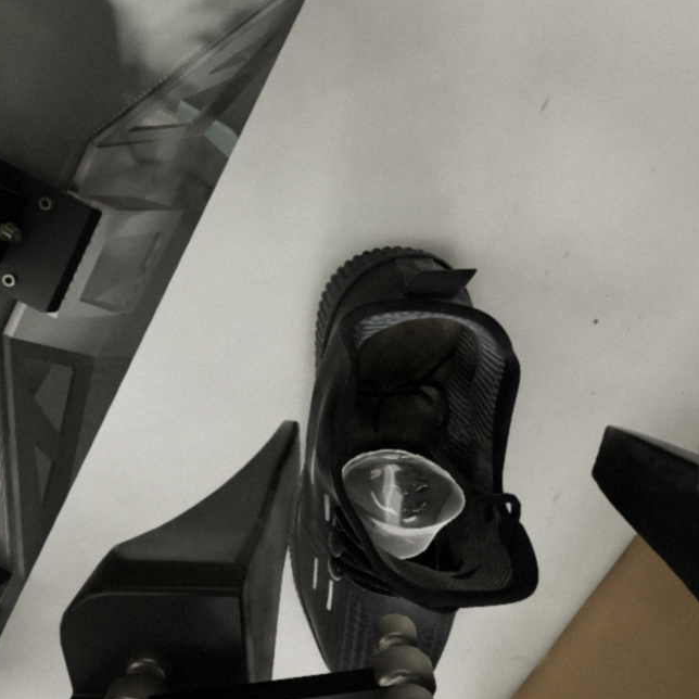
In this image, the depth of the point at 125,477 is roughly 22.1 centimetres.
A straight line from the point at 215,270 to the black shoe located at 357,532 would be 15.7 centimetres long.
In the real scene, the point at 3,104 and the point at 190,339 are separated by 17.3 centimetres, point to point.
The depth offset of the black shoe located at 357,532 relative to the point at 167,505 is -9.7 centimetres.
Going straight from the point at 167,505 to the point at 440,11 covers 33.2 centimetres.
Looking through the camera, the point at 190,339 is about 20.9 centimetres away.
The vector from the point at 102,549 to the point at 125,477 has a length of 5.3 centimetres.
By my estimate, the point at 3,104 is 19.2 centimetres from the camera.
